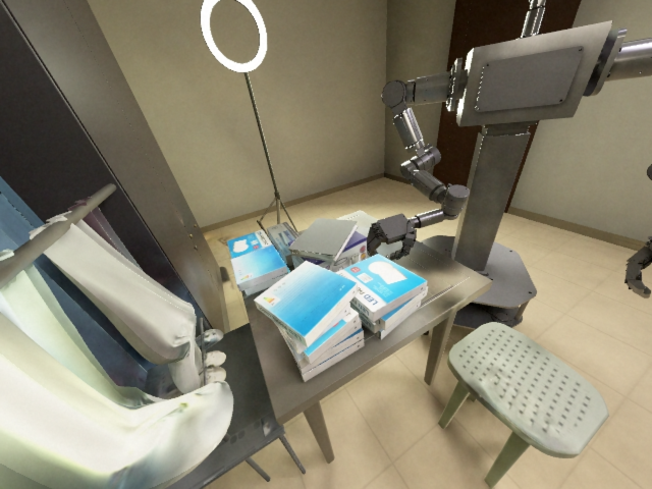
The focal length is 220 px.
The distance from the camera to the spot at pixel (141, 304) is 19.6in.
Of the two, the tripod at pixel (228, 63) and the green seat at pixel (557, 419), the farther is the tripod.
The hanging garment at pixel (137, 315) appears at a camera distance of 18.4in.
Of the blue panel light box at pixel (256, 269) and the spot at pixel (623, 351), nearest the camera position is the blue panel light box at pixel (256, 269).
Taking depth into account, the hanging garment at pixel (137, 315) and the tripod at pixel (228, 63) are 56.8in apart.
